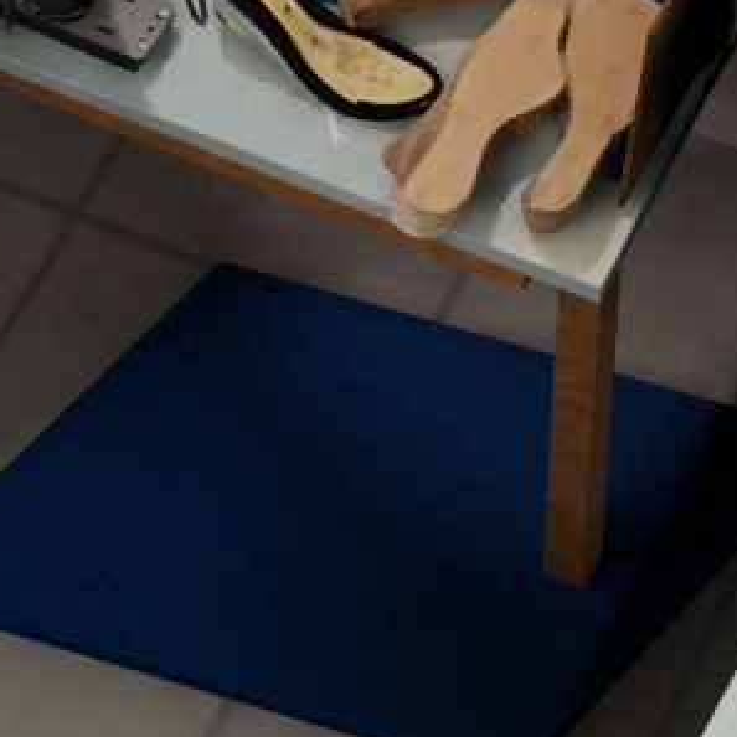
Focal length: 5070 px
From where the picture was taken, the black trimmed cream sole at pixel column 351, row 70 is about 4.52m away.
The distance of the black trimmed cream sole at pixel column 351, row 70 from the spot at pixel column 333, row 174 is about 0.10m.
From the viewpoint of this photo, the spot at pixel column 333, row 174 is 4.48m away.
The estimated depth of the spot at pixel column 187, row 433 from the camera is 5.16m.
